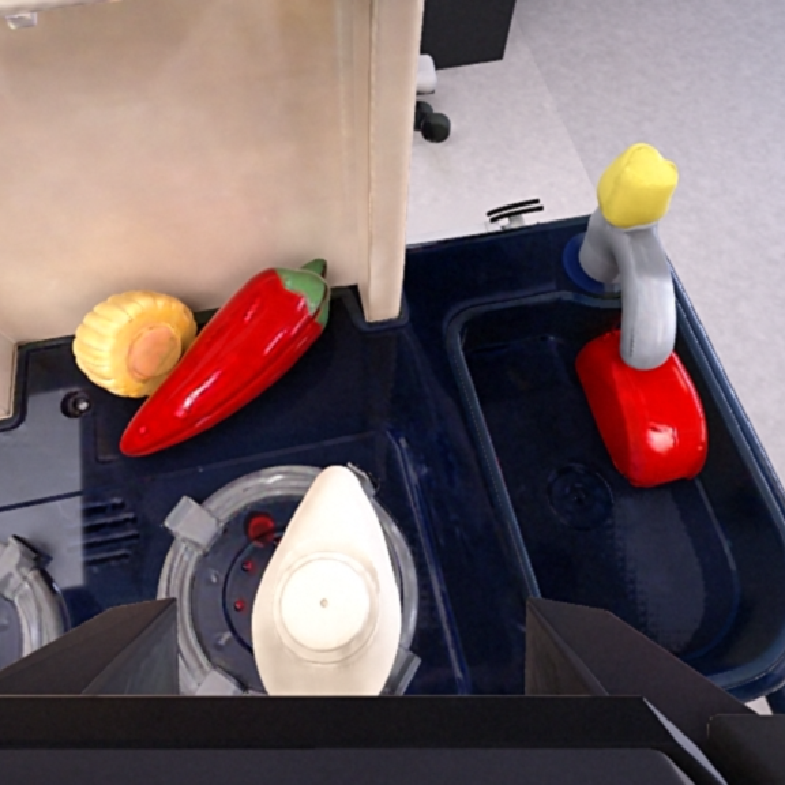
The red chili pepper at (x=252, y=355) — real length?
9.2 centimeters
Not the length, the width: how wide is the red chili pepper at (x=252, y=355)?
2.9 centimeters
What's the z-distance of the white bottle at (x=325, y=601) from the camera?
8.8 centimeters
